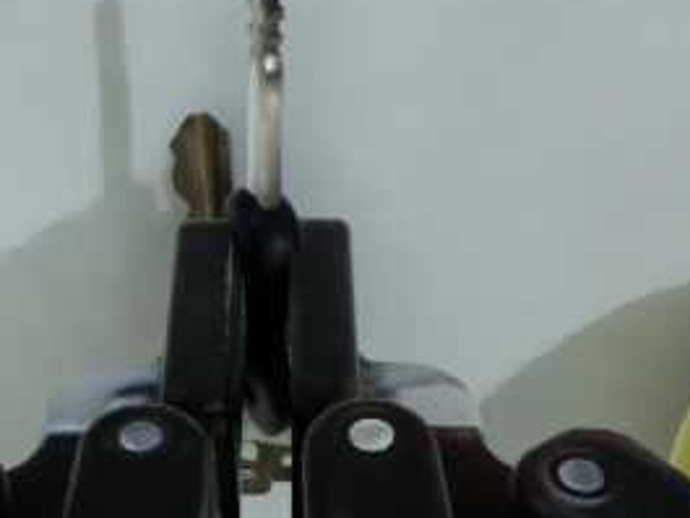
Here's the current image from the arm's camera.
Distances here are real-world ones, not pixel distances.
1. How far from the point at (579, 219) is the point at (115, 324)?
6.8 cm.
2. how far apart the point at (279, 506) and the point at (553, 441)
10.1 cm.
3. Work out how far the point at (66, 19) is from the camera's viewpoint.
17.5 cm.
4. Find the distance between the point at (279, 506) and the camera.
21.9 cm.
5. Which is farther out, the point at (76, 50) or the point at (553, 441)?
The point at (76, 50).
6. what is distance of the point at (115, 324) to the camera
20.1 cm.
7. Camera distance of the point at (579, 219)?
19.3 cm.
